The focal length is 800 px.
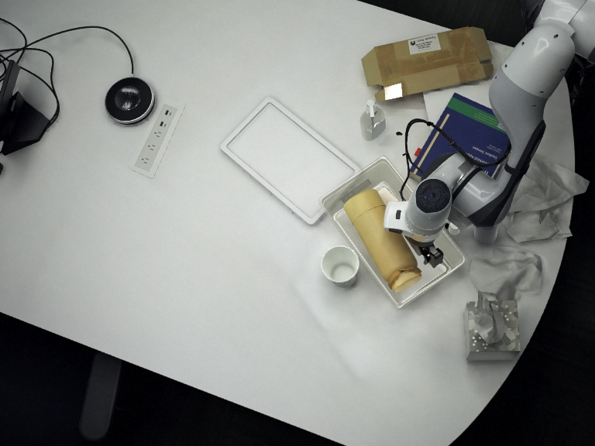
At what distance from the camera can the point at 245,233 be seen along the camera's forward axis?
1.992 metres

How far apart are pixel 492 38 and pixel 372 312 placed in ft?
4.628

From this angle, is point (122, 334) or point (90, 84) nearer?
point (122, 334)

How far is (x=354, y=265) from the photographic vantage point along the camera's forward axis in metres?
1.891

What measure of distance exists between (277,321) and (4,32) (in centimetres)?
116.2

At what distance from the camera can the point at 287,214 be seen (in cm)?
199.3

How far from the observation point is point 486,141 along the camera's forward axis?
6.337 ft

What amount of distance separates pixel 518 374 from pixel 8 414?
1.512m

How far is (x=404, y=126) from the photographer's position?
202.6cm

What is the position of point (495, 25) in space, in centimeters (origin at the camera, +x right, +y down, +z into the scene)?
(71.2, -71.0, 288.1)

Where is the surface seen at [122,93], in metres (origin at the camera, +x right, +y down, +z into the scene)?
(-0.464, -0.344, 2.125)

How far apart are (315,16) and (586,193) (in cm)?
106.7

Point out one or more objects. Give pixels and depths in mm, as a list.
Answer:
- white rectangular slab (295, 159): 2025 mm
- grey tissue box (492, 339): 1666 mm
- yellow cylinder (391, 255): 1831 mm
- brown cardboard box (445, 65): 1993 mm
- black round speaker puck (123, 97): 2120 mm
- white napkin (516, 270): 1859 mm

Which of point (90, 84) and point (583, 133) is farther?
point (583, 133)

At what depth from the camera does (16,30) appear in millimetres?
2270

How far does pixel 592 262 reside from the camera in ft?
8.447

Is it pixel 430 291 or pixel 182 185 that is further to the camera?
pixel 182 185

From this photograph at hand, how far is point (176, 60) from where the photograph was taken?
217.2 cm
